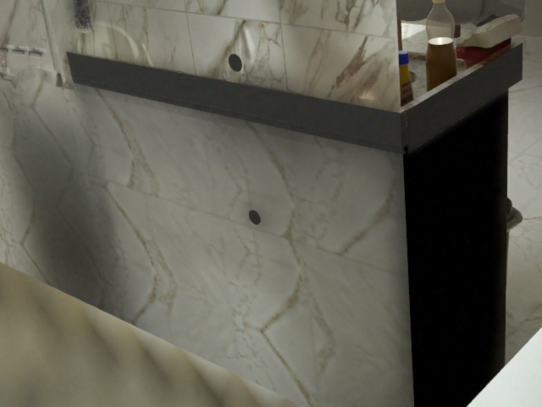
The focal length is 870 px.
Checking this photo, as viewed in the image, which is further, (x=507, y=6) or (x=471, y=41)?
(x=507, y=6)

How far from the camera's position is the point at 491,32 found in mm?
2018

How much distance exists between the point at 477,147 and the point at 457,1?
1.254ft

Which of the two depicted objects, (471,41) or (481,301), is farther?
(481,301)

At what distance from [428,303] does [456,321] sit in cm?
18.2

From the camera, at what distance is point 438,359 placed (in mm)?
2179

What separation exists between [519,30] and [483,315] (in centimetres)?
75.5

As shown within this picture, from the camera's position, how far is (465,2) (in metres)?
2.185

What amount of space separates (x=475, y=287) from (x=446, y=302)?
5.65 inches

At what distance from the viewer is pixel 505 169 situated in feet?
7.305

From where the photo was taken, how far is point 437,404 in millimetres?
2232

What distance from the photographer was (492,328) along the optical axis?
7.829 feet

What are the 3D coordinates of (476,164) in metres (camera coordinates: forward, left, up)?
(2.102, -0.498, 0.095)

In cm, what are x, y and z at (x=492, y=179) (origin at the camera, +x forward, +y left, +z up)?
(218.5, -55.8, 6.1)

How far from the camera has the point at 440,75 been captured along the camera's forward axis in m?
1.974

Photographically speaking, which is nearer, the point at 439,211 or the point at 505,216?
the point at 439,211

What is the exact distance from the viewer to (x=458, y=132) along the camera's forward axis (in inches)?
78.79
